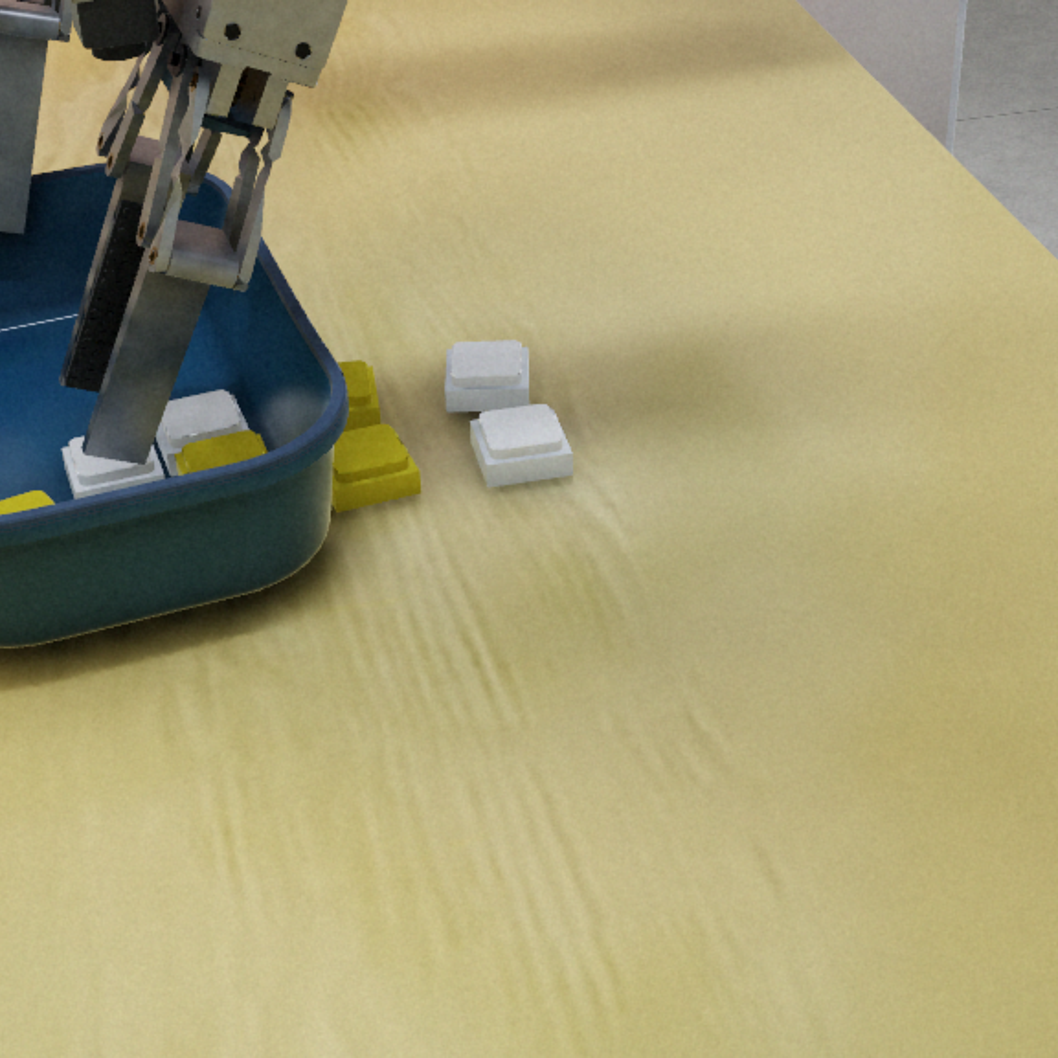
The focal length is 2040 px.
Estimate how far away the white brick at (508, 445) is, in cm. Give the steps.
Physical span ≈ 3.4 cm
Edge pixels: (473, 451), (565, 438)
Span in pixels = √((565 − 473)² + (451 − 438)²) = 93 px
Depth = focal length × physical span ÷ span in pixels = 2040 × 3.4 ÷ 93 = 74.6 cm
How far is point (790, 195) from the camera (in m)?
0.911
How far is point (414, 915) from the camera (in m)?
0.553
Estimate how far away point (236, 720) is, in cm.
62.3
